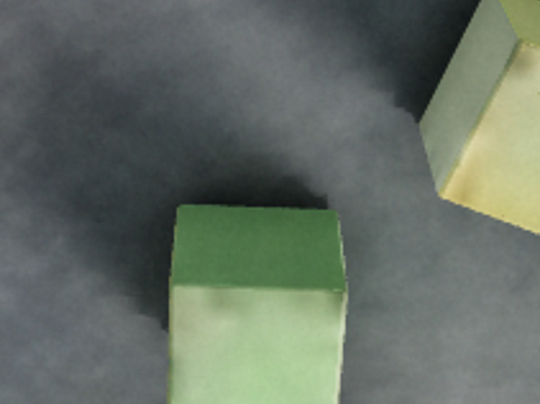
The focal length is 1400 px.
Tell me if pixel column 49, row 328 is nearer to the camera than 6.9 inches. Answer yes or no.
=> no
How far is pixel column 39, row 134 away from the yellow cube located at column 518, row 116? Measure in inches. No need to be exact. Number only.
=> 4
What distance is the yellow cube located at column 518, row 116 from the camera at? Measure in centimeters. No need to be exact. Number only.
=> 26
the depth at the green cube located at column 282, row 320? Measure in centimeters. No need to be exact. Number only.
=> 28
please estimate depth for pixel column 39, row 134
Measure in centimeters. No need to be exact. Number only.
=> 30
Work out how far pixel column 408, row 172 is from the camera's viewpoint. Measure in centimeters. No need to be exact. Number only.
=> 30
